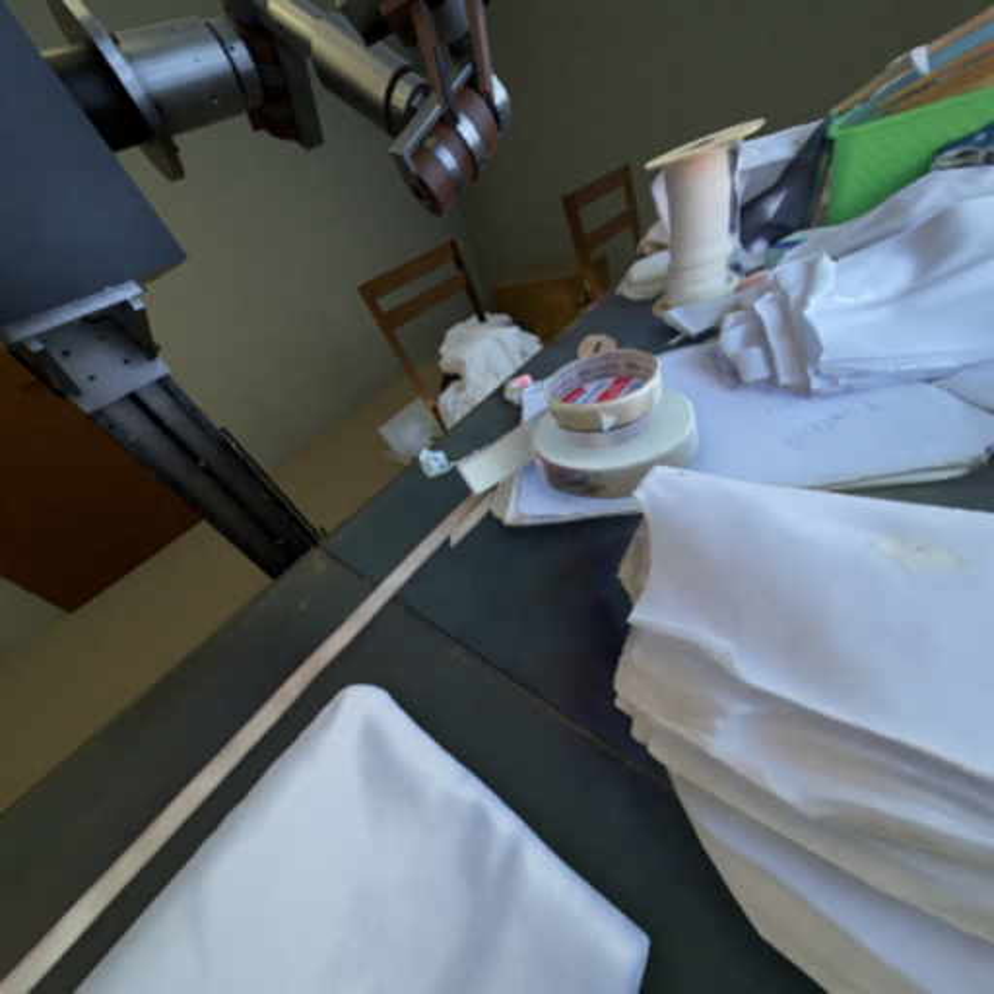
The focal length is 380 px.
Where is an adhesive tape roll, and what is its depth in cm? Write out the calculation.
Position in the image: (629, 410)
Endpoints: (549, 405), (659, 378)
Span in pixels = sqrt((659 - 549)^2 + (405 - 378)^2) = 113 px
True span: about 7.4 cm
Distance = focal length * true span / span in pixels = 380 * 7.4 / 113 = 24.9 cm
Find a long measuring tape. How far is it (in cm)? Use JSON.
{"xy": [90, 911], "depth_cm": 19.5}
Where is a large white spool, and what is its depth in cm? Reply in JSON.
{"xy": [705, 233], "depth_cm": 44.5}
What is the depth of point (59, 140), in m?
0.419
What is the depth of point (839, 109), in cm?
43.0
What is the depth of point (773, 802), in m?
0.123
